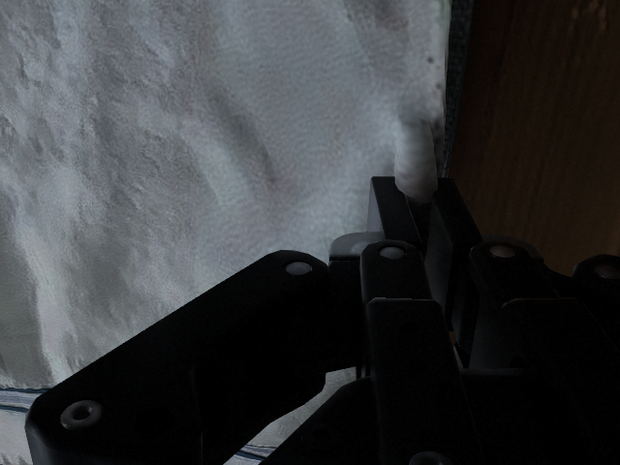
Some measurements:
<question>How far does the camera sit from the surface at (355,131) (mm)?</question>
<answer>178 millimetres</answer>
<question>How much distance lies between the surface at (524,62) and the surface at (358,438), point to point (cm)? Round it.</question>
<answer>17 centimetres</answer>
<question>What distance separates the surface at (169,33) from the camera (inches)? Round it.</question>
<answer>7 inches</answer>
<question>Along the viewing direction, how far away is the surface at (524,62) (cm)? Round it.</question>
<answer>22 centimetres</answer>
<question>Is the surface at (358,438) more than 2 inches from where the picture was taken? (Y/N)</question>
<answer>Y</answer>
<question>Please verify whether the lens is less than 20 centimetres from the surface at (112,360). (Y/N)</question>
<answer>Y</answer>
